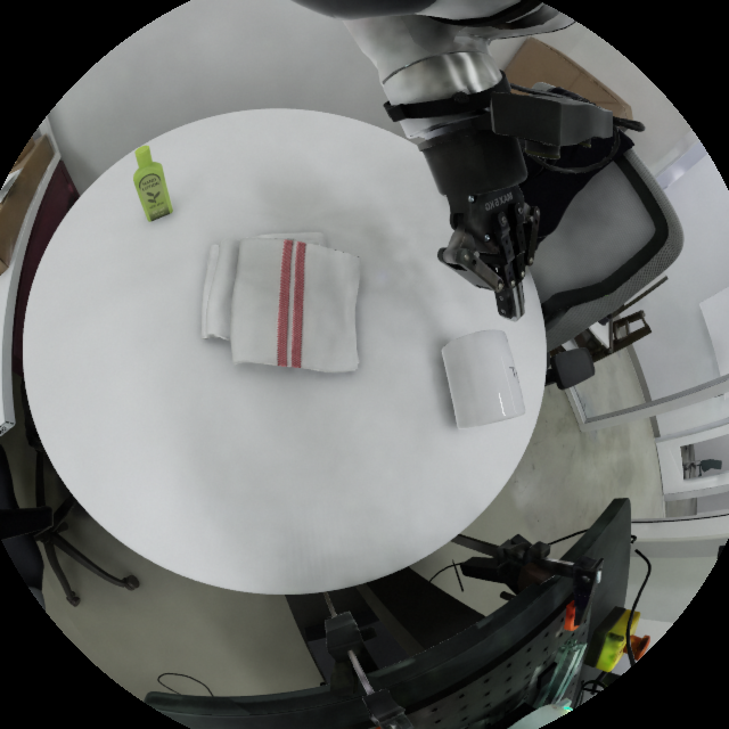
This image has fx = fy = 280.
Depth of the green bottle @ column 150, row 197 from the viewer? (Unit: m) -> 0.241 meters
How far off is the green bottle @ column 150, row 197 from the white mug @ column 491, row 377? (Unit: m) -> 0.471 meters
Distance of the white mug @ column 491, row 377 from the lens? (Unit: m) -> 0.262 meters
Work out how far the white towel @ column 280, row 292 is from the camera's viewpoint. (Unit: m) -> 0.256 meters
Depth estimate for pixel column 595, row 207, please. (Unit: m) -> 0.286 meters
Depth of pixel column 238, row 607 from the viewer? (Unit: m) -> 0.672 meters
What's the distance from my viewpoint to pixel column 161, row 347? (Unit: m) -> 0.243 meters
How far is it from the white towel @ column 280, row 292 over to pixel column 355, row 81? (Unit: m) -> 0.978 meters
